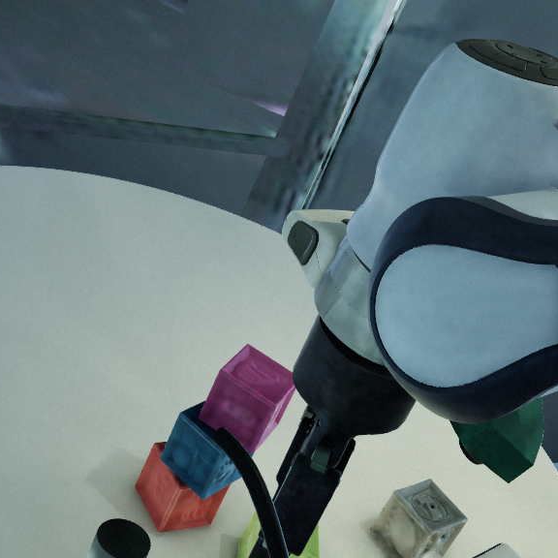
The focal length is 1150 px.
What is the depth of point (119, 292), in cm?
125.1
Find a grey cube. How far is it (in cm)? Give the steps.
Location: (438, 525)
Endpoints: (388, 552), (447, 497)
Size in the image = √((447 - 388)² + (552 - 497)²) = 81 px
Real size ≈ 7.6 cm
Depth = focal length · real size / size in the image = 1150 · 7.6 / 81 = 107.9 cm
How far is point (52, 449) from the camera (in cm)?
101.5
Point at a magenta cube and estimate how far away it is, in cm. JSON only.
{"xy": [250, 409], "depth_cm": 92.6}
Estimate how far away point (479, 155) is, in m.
0.57
